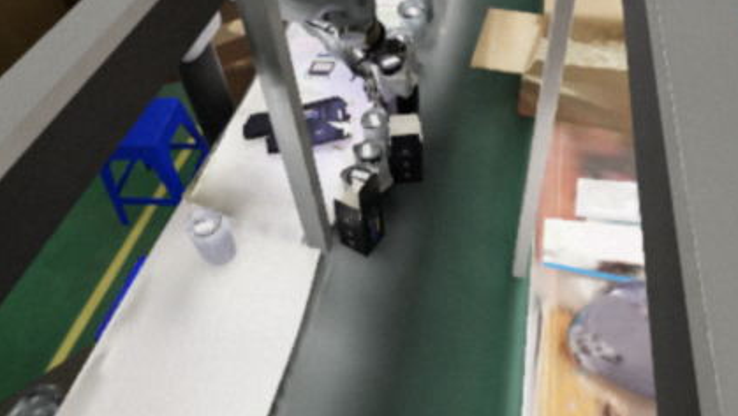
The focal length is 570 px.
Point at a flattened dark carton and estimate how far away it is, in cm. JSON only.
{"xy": [323, 126], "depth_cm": 158.2}
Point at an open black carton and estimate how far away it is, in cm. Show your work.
Location: (404, 147)
Edge pixels: (405, 114), (405, 183)
Span in pixels = 183 − 114 = 69 px
Actual span ≈ 17.7 cm
Distance = focal length × actual span / span in pixels = 570 × 17.7 / 69 = 146.2 cm
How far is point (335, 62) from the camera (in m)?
1.832
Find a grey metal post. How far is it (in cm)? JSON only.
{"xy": [261, 23], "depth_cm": 89.7}
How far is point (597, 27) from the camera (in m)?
1.569
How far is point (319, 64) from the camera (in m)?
1.837
